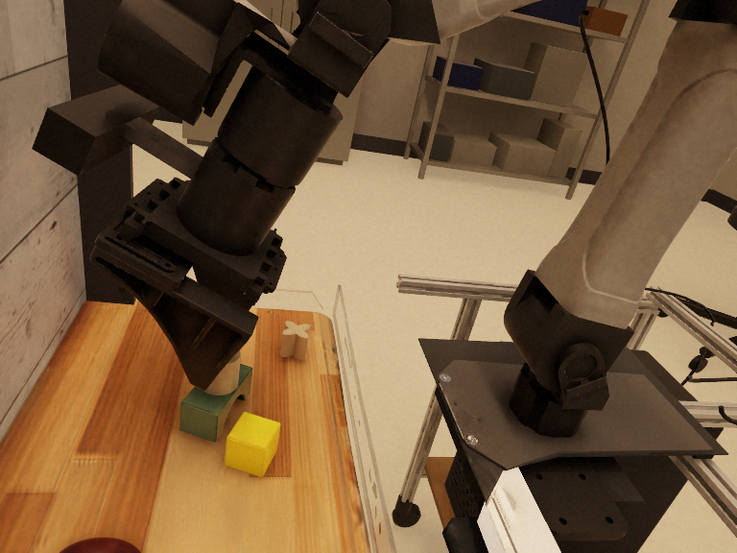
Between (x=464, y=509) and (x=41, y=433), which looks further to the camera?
(x=464, y=509)

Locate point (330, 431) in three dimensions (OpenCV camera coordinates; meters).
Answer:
(-0.031, 0.127, 0.419)

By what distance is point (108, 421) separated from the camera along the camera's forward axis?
1.264ft

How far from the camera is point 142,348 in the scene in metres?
0.47

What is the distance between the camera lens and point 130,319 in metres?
0.50

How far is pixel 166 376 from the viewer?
438 millimetres

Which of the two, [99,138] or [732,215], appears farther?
[732,215]

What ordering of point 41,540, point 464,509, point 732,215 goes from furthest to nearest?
point 732,215
point 464,509
point 41,540

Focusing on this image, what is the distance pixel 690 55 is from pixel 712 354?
165.9 cm

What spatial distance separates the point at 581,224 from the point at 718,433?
1.515 feet

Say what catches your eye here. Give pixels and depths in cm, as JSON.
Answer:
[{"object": "yellow cube", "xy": [246, 454], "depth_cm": 36.0}, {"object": "green arch block", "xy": [203, 409], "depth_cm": 37.4}, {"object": "cross shaped block", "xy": [296, 336], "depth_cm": 48.3}]

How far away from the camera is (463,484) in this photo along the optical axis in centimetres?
77.9

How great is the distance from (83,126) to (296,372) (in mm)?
281

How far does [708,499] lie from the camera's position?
439mm

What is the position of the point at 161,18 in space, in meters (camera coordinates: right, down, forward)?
(-0.100, -0.124, 0.247)

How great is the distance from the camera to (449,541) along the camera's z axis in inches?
14.78

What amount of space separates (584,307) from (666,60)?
0.17 m

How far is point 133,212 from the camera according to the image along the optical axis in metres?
0.30
